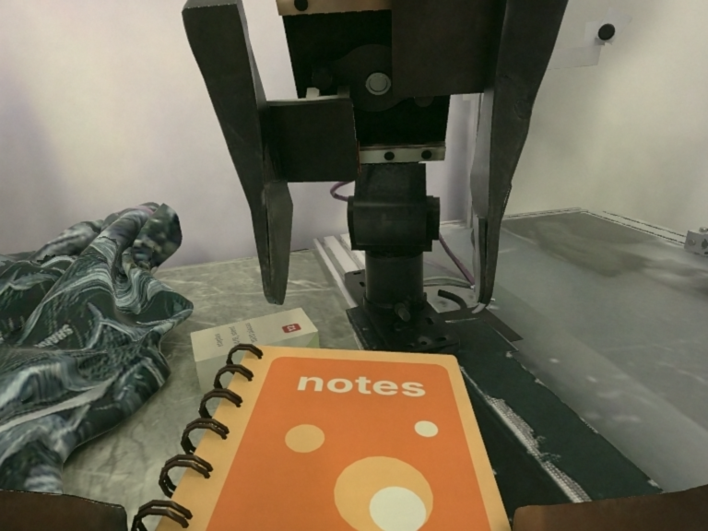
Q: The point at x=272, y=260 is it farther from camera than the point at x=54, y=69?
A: no
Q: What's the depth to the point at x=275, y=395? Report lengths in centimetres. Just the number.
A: 13
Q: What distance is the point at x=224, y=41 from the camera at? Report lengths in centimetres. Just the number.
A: 16
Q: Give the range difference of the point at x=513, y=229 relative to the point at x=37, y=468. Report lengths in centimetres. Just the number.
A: 49
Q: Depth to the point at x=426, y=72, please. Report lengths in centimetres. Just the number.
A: 19
